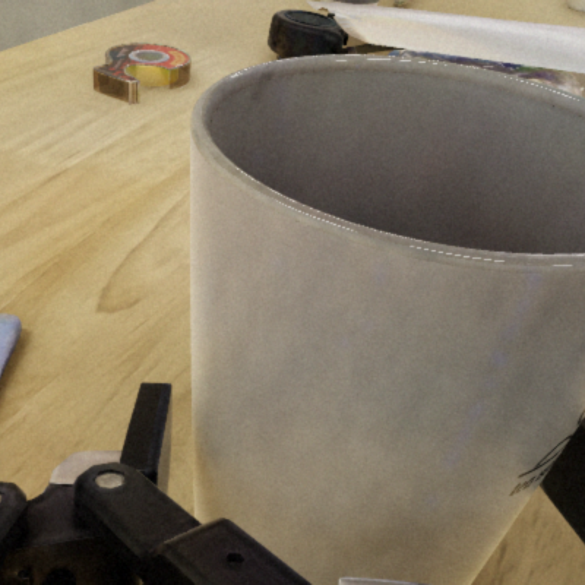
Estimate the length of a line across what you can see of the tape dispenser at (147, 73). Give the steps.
True size ≈ 7.1 cm
Endpoints: (93, 73), (190, 73)
Size in the image = 190 − 93 = 97 px
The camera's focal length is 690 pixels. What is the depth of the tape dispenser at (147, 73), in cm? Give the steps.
Distance from the camera = focal length × true size ÷ size in the image = 690 × 7.1 ÷ 97 = 50.5 cm
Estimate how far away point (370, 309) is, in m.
0.09
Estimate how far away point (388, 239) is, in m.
0.09
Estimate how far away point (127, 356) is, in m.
0.26
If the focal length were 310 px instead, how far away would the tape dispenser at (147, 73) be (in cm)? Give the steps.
Distance from the camera = focal length × true size ÷ size in the image = 310 × 7.1 ÷ 97 = 22.7 cm
